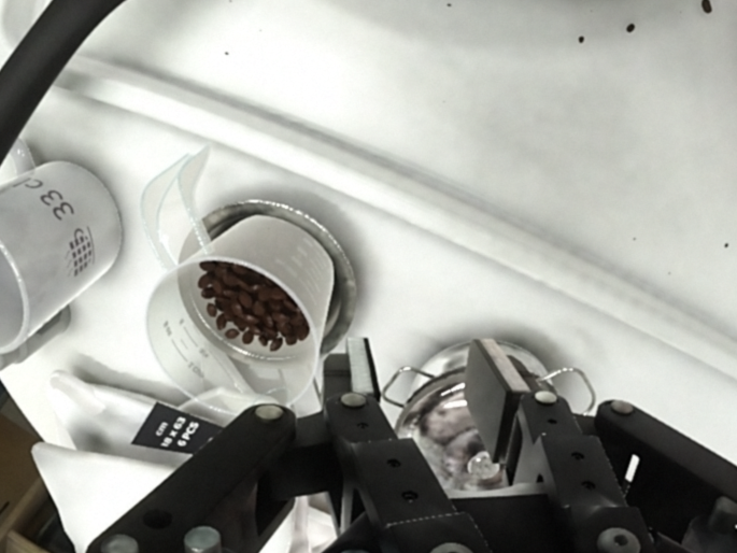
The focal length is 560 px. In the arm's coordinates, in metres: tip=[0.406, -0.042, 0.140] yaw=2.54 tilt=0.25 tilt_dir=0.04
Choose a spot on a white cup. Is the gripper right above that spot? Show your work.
White cup: pixel (71, 222)
Where the gripper would land: (427, 219)
Gap right in the image ≈ -0.185 m
Gap up in the image ≈ -0.002 m
Image right, in the arm's axes = (cos(yaw), sin(yaw)) = (cos(2.54), sin(2.54)) = (-0.824, 0.566)
Image up, in the arm's axes = (-sin(yaw), cos(yaw)) = (-0.566, -0.824)
Move = gap right × image right + gap up × image up = -0.185 × (-0.824, 0.566) + (-0.002) × (-0.566, -0.824) = (0.154, -0.103) m
New position = tip + move = (0.406, -0.042) + (0.154, -0.103) = (0.560, -0.145) m
Length of the move = √(0.154² + (-0.103)²) = 0.185 m
Lined up (within 0.02 m)? 0.185 ≥ 0.02, so no
